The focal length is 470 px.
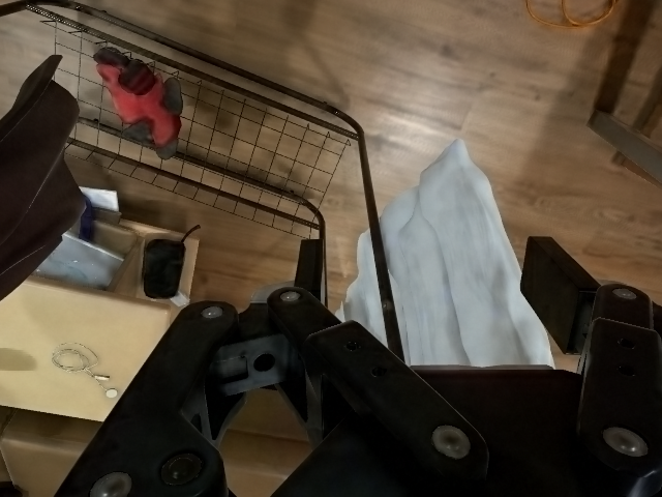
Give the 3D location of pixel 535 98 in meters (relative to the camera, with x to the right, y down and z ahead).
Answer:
(0.581, -0.425, 1.320)

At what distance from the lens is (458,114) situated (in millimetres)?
1343

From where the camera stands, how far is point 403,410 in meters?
0.074

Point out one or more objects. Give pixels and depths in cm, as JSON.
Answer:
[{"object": "red gloves", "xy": [150, 105], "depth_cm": 112.6}, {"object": "clothes rack", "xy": [379, 258], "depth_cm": 76.5}, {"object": "black pouch", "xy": [172, 262], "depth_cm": 137.4}, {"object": "maroon garment", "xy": [18, 222], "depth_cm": 63.2}]

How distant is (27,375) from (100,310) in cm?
34.8

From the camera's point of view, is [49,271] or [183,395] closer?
[183,395]

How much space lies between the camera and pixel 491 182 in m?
1.467

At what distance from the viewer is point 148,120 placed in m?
1.147

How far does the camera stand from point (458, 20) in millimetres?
1204

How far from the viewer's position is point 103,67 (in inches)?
42.58

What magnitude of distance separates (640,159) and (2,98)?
66.58 inches

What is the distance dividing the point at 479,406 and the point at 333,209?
1.440 m

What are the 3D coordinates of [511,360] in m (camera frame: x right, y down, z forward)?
(0.154, 0.096, 0.397)

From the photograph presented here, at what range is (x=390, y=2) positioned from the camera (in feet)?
3.870

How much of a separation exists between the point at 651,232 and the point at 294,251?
1.220m

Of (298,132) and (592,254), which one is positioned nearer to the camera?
(298,132)

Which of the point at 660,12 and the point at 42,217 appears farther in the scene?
the point at 660,12

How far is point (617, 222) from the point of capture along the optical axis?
155.4cm
